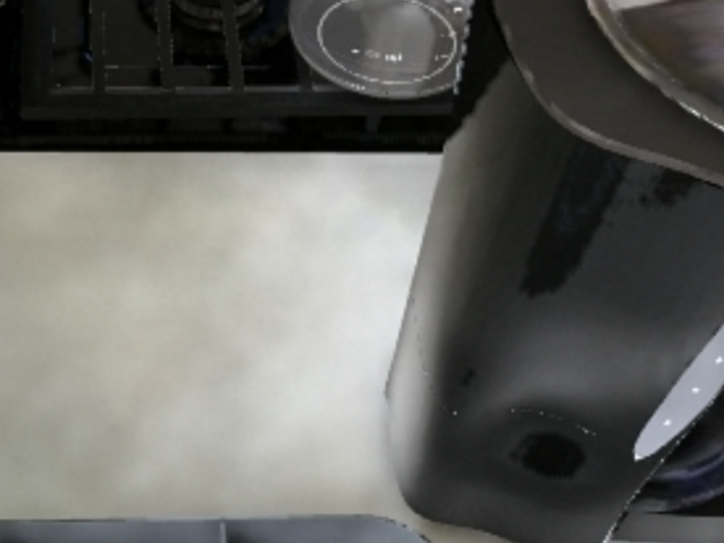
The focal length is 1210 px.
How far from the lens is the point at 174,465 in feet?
2.35

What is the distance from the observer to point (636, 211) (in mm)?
514

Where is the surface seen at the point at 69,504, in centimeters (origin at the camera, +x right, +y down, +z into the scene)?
(-17.0, 13.7, 68.7)

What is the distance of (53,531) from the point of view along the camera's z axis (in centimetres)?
51.3

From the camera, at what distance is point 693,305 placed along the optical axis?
1.807 ft

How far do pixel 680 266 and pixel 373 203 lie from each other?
378 millimetres

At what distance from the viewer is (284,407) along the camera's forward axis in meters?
0.76

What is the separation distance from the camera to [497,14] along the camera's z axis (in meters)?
0.53

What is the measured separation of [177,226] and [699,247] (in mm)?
415

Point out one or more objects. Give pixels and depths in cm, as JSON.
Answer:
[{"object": "coffee maker", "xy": [567, 198], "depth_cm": 52.0}, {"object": "stove", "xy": [87, 103], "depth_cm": 86.5}]

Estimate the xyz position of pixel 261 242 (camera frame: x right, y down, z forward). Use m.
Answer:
(-0.071, -0.020, 0.846)

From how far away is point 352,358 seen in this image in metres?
0.79

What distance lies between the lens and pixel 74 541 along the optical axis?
521 millimetres
